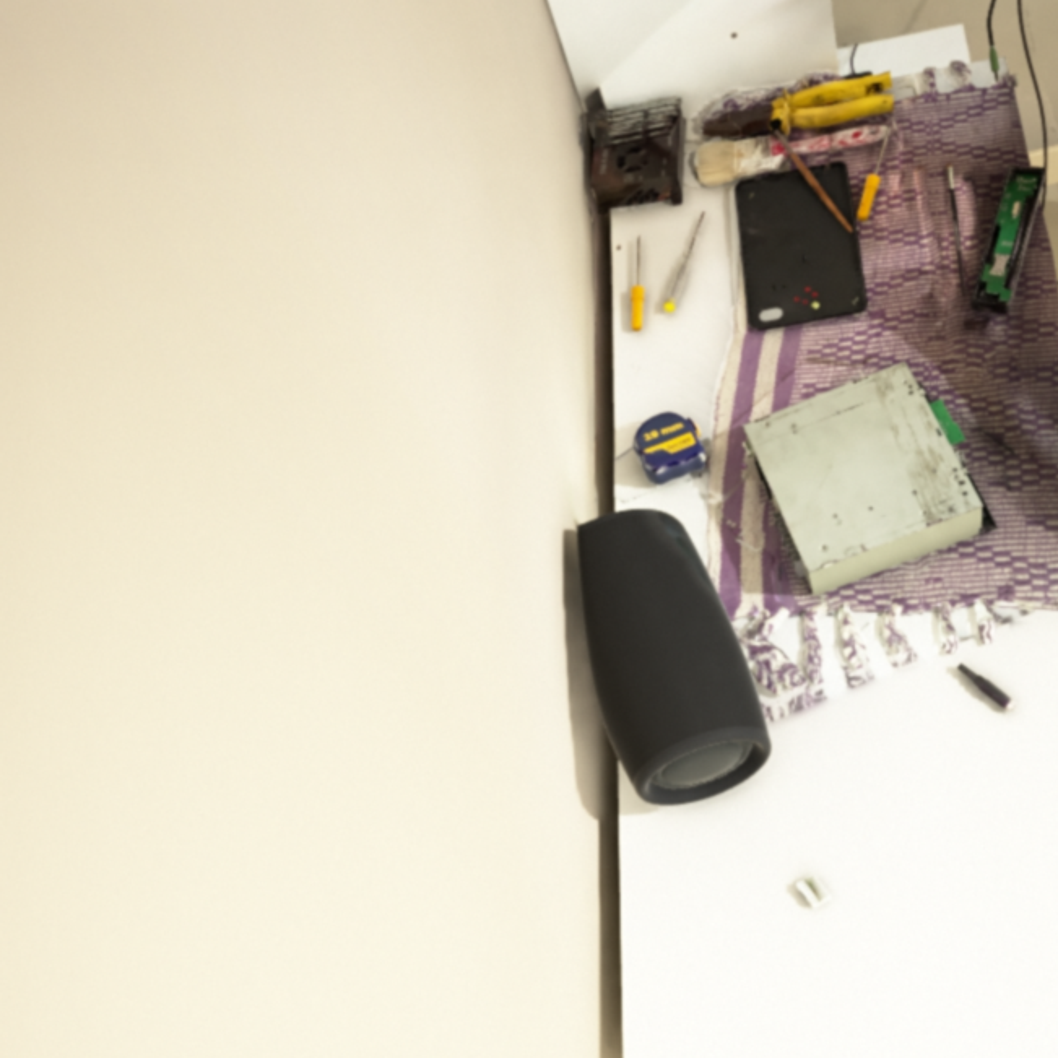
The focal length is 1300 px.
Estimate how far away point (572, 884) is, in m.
1.049
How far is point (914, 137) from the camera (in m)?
1.397
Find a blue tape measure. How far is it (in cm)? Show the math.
Position in the image: (662, 447)
Opposite edges: (657, 414), (680, 477)
Apparent span = sqrt((680 - 657)**2 + (477 - 414)**2) = 67 px
True span ~ 6.7 cm
Distance = focal length * true span / apparent span = 1300 * 6.7 / 67 = 130.0 cm
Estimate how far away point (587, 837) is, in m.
1.114
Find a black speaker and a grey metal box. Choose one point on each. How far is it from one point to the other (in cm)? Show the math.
Black speaker: at (647, 613), depth ~ 106.8 cm
Grey metal box: at (845, 473), depth ~ 118.1 cm
Difference in the image plane ~ 22.2 cm
Depth difference = 118.1 - 106.8 = 11.3 cm
Total distance = sqrt(difference in the image plane**2 + depth difference**2) = sqrt(22.2**2 + 11.3**2) = 24.9 cm
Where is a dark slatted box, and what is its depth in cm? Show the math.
Position in the image: (647, 182)
Opposite edges: (591, 168), (684, 157)
Apparent span = sqrt((684 - 591)**2 + (168 - 157)**2) = 94 px
True span ~ 10.2 cm
Distance = focal length * true span / apparent span = 1300 * 10.2 / 94 = 141.1 cm
